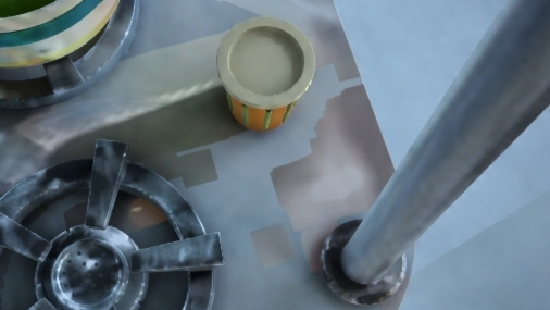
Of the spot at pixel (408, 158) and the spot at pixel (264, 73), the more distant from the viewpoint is the spot at pixel (264, 73).
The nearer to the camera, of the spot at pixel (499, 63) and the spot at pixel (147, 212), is the spot at pixel (499, 63).
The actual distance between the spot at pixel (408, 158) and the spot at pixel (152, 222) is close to 0.199 metres.
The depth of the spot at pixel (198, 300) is 0.422 metres.
